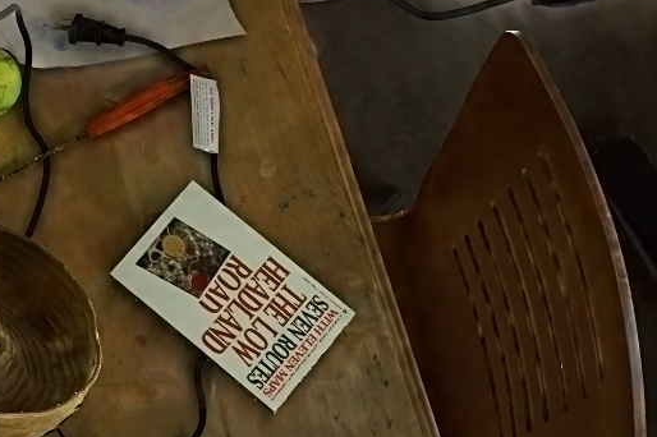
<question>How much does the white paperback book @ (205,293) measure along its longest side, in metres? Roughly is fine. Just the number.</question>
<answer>0.2</answer>
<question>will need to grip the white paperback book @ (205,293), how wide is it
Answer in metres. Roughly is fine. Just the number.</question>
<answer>0.1</answer>
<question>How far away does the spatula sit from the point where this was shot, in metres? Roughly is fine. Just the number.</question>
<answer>1.6</answer>
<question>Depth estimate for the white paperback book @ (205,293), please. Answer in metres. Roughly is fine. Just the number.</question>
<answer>1.5</answer>
